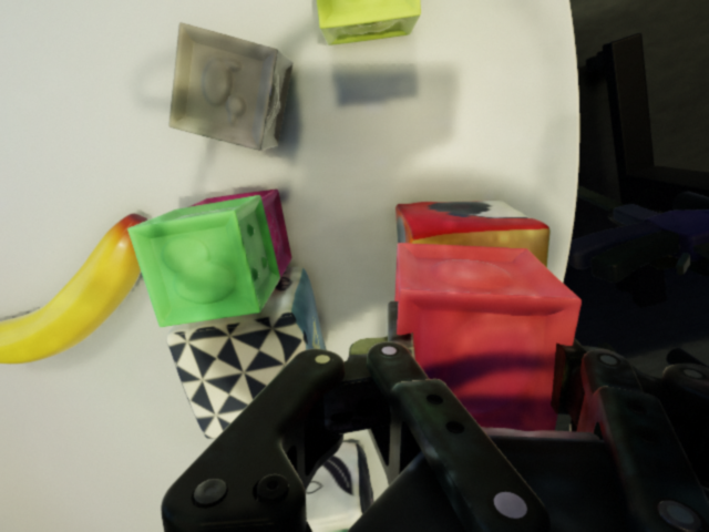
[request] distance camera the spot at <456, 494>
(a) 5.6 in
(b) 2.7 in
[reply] (b) 2.7 in
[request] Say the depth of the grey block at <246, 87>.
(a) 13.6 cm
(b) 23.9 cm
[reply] (b) 23.9 cm
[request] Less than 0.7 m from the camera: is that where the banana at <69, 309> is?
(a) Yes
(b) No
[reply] (a) Yes
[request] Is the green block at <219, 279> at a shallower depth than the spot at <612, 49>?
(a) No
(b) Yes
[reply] (b) Yes
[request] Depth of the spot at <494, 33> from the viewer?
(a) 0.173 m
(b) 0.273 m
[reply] (b) 0.273 m
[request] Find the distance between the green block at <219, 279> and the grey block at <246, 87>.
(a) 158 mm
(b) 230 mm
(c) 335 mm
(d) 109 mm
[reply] (d) 109 mm
